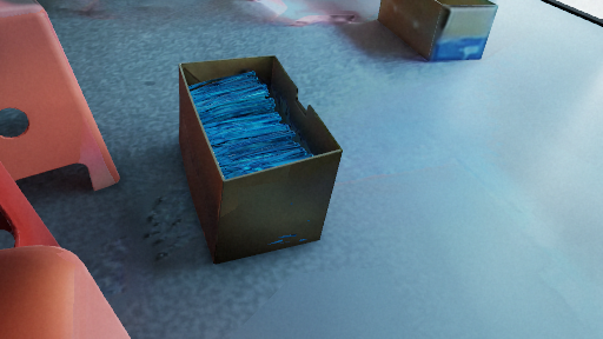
Operator: depth of the brown cardboard box seen at (257, 211)
Give it in inches. Roughly is fine.
Robot: 28
Operator: Compared with point (35, 285), is point (271, 70) farther from the camera?
Robot: yes
Operator: In this picture, how far from the camera is point (24, 256) in inches? Roughly is fine.
Robot: 7
Operator: What's farther from the viewpoint: point (445, 15) or point (244, 197)?
Robot: point (445, 15)
Operator: what is distance of point (27, 25) to the camera
Give it in inches. Roughly is fine.
Robot: 27
